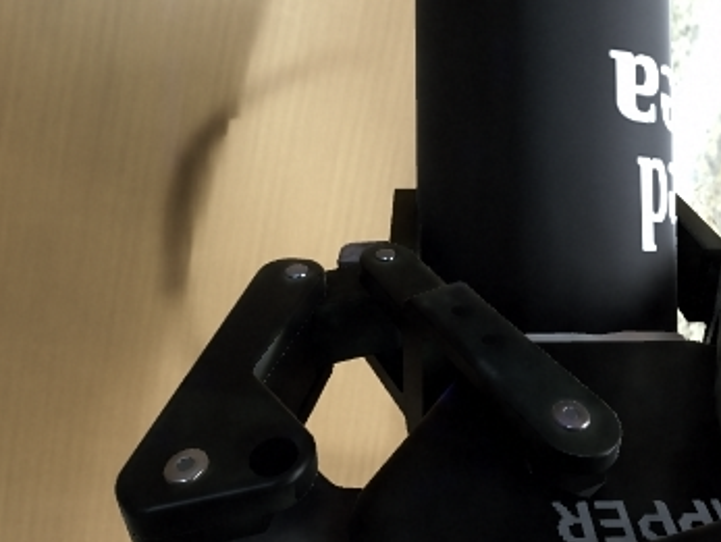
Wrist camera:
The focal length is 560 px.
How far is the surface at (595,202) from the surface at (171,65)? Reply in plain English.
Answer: Just about 21 cm.
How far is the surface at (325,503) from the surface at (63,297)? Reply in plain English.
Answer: Just about 24 cm.
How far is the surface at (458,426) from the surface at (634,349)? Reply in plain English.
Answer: Just about 4 cm.
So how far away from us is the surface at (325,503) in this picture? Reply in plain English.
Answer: Around 8 cm.
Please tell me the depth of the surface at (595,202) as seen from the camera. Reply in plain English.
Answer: It's 11 cm away.
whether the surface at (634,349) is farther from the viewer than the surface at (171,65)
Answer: No.
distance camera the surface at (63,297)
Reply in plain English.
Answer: I'd estimate 28 cm.
